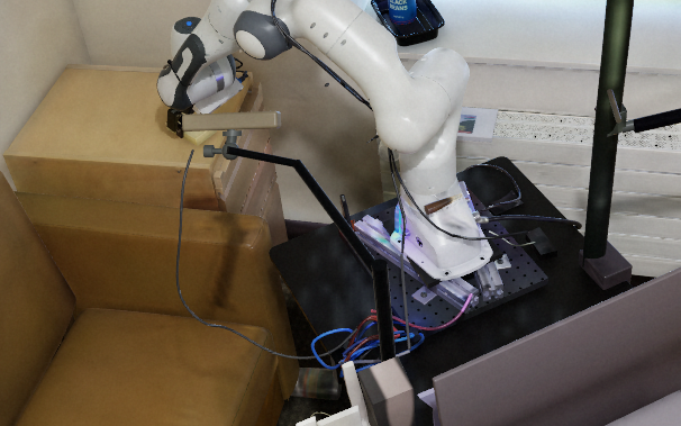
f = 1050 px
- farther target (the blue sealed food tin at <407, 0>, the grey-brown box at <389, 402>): blue sealed food tin
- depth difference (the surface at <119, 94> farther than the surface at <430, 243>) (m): 0.70
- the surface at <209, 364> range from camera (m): 2.45
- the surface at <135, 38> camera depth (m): 2.93
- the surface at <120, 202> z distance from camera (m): 2.52
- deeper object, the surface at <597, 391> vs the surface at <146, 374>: surface at <146, 374>
